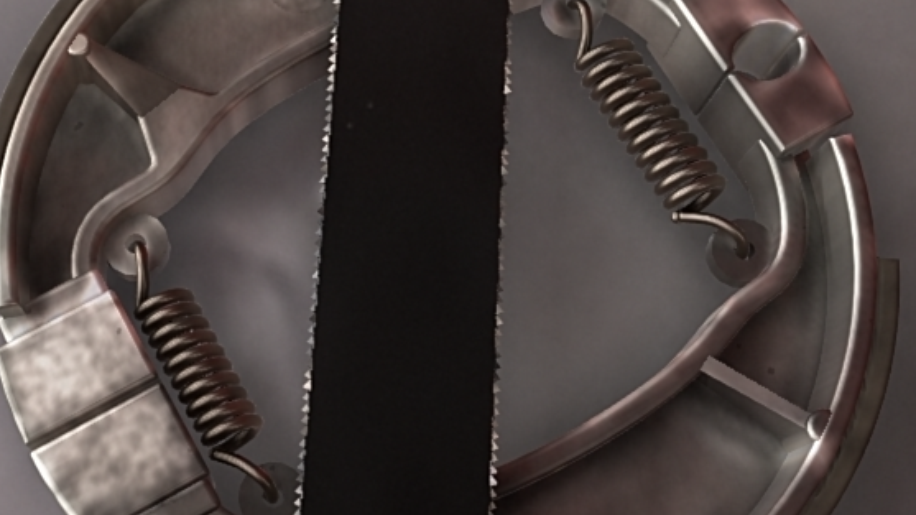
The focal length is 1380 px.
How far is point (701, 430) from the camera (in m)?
0.176
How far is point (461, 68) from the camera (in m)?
0.180
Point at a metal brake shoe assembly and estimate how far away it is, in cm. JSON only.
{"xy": [811, 324], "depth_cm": 18.0}
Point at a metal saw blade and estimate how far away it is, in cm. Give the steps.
Position in the image: (416, 316)
Edge pixels: (316, 241), (501, 249)
Span in the image = sqrt((501 - 316)^2 + (249 - 241)^2) = 185 px
True span: about 2.3 cm
Depth = focal length * true span / span in the image = 1380 * 2.3 / 185 = 17.2 cm
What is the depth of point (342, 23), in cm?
18.2
